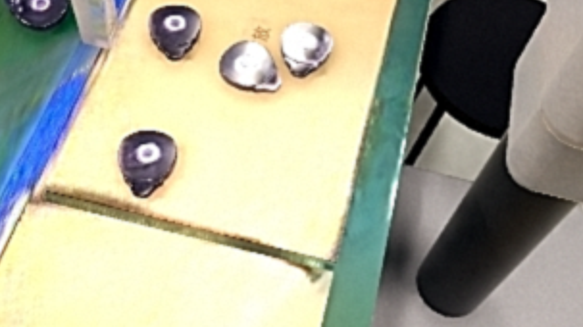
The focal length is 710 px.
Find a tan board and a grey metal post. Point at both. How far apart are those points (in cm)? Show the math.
Tan board: pixel (239, 152), depth ≈ 88.1 cm
Grey metal post: pixel (97, 18), depth ≈ 88.5 cm
Offset in the image plane ≈ 24.3 cm
Depth offset = 88.5 - 88.1 = 0.4 cm
Straight-line distance = √(offset in the image plane² + depth offset²) = √(24.3² + 0.4²) = 24.3 cm
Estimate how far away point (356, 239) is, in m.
0.842
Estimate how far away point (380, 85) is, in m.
0.958
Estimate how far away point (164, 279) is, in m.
0.792
